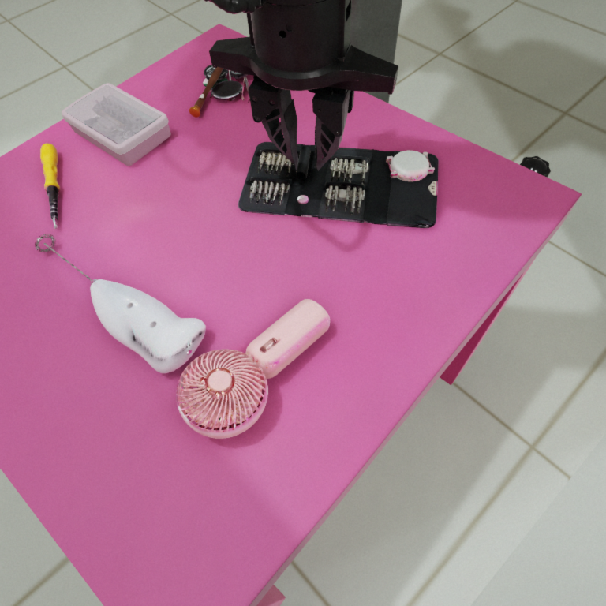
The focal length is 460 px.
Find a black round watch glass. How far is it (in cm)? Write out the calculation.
Position in the image: (232, 86)
Edge pixels: (211, 90), (242, 90)
Size in the image = 242 − 211 = 31 px
True size ≈ 4.0 cm
Depth = focal length × true size ÷ size in the image = 460 × 4.0 ÷ 31 = 59.4 cm
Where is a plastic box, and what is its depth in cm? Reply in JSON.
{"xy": [98, 110], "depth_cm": 53.4}
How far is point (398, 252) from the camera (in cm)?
44.5
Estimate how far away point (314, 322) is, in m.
0.375
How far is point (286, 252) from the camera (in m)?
0.452
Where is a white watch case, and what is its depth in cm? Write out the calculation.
Position in the image: (400, 170)
Edge pixels: (390, 171), (429, 160)
Size in the image = √((429 − 390)² + (171 − 160)²) = 41 px
True size ≈ 4.5 cm
Depth = focal length × true size ÷ size in the image = 460 × 4.5 ÷ 41 = 50.5 cm
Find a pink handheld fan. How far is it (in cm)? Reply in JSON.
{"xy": [218, 378], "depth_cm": 33.6}
